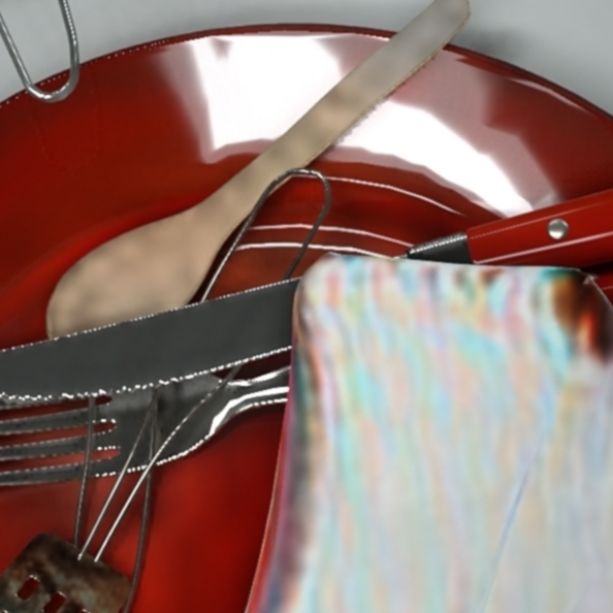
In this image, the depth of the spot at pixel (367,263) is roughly 480 mm.
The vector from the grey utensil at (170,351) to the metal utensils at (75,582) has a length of 57 mm.
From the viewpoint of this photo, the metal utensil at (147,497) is 506 mm away.
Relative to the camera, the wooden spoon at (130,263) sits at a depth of 524 mm.
